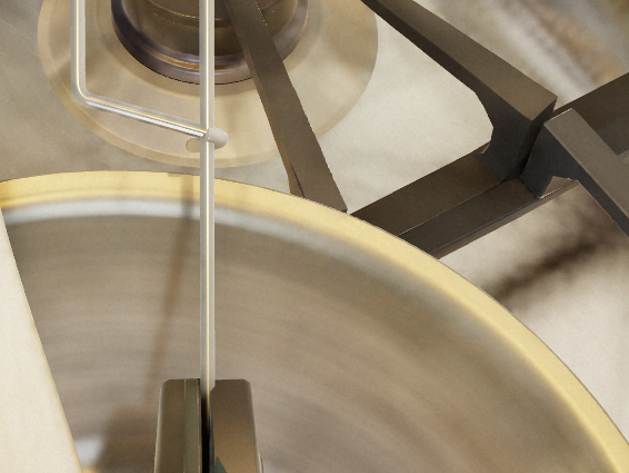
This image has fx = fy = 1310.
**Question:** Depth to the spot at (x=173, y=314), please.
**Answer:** 0.252 metres

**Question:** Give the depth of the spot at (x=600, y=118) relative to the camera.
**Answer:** 0.412 metres

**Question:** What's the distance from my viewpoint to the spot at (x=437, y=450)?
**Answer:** 0.249 metres

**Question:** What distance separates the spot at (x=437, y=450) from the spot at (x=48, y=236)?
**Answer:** 0.083 metres

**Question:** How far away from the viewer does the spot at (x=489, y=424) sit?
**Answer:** 0.228 metres

